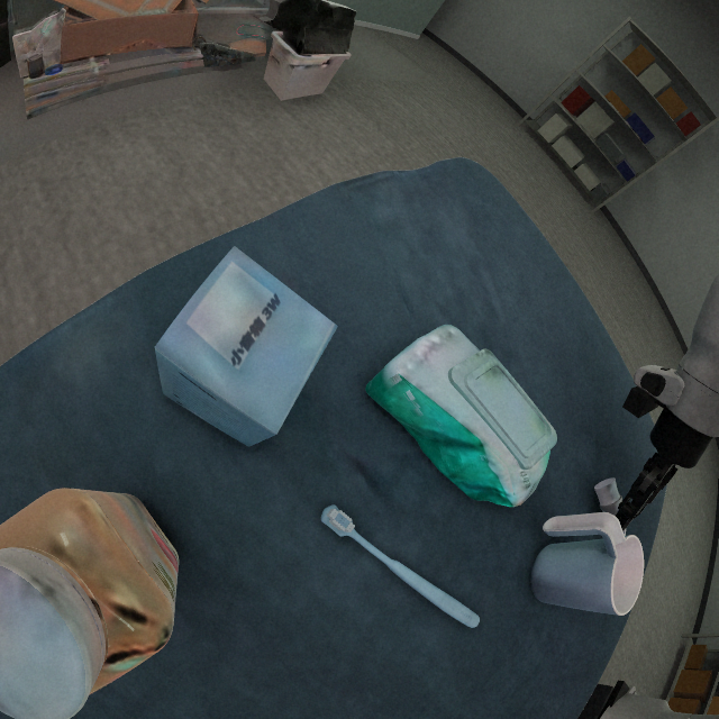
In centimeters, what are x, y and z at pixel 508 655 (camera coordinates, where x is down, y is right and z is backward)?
(29.9, 15.0, -26.1)

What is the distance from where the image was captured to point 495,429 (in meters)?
0.263

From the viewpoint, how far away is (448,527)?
0.286 meters

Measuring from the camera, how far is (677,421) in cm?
28.3

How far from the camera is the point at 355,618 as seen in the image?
225 mm

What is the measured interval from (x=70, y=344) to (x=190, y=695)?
10.31 inches

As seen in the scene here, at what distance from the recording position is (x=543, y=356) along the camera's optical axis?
0.426 m

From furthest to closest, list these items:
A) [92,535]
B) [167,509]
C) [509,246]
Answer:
[509,246] → [167,509] → [92,535]

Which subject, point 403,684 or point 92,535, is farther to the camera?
point 403,684

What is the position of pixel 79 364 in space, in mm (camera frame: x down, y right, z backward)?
(4, -196, -203)

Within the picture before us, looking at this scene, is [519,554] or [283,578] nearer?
[283,578]

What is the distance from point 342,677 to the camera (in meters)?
0.201

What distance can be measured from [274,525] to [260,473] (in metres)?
0.038

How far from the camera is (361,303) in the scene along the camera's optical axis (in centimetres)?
32.6

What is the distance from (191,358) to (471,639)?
0.328 m

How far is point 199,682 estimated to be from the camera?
0.161 metres

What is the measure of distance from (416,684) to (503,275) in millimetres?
469

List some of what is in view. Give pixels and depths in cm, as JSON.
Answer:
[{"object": "light blue toothbrush", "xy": [426, 590], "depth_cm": 24.7}, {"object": "small blue box", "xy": [244, 374], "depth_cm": 17.4}]
